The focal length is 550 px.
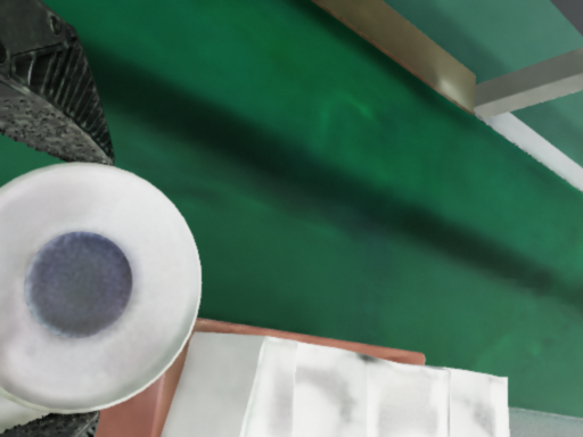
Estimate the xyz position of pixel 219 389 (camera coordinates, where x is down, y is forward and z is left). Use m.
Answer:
(0.091, 0.292, 0.038)

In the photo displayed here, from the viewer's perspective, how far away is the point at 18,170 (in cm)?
41.2

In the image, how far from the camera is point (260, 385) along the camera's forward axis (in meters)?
0.274

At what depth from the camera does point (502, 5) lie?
93.4 cm

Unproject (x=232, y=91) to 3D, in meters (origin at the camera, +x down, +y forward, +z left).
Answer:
(-0.127, 0.548, 0.059)

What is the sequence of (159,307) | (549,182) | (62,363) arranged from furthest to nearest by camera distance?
(549,182) → (159,307) → (62,363)

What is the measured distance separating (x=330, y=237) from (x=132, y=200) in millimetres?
433

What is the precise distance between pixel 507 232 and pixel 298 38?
1.509 ft

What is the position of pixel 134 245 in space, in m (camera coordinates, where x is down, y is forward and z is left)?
(0.009, 0.192, 0.055)

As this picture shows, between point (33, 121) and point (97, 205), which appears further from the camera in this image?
point (97, 205)

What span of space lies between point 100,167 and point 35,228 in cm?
2.7

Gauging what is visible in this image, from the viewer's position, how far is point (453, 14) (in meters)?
0.830

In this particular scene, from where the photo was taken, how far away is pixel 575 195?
102.4 cm

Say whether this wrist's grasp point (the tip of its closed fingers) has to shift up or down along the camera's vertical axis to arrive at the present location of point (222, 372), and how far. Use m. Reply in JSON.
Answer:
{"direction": "down", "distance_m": 0.059}

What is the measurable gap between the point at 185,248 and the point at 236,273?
13.00 inches

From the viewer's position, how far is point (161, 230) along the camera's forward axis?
19.3cm

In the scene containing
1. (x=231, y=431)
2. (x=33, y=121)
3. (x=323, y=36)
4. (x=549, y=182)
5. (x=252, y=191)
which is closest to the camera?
(x=33, y=121)

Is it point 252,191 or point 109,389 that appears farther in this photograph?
point 252,191

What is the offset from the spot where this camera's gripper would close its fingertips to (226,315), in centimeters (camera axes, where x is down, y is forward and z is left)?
(6.6, 30.9, -0.5)

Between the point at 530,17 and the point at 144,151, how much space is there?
0.823 metres

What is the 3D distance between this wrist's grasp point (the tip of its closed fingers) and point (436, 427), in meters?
0.242

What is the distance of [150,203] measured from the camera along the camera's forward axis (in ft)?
0.622

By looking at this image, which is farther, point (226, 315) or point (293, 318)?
point (293, 318)

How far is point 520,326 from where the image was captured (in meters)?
0.840

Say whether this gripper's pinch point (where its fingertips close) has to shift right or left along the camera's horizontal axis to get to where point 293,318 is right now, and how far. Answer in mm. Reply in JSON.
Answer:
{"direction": "right", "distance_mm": 67}

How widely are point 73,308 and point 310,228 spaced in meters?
0.421

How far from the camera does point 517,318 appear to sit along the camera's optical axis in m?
0.836
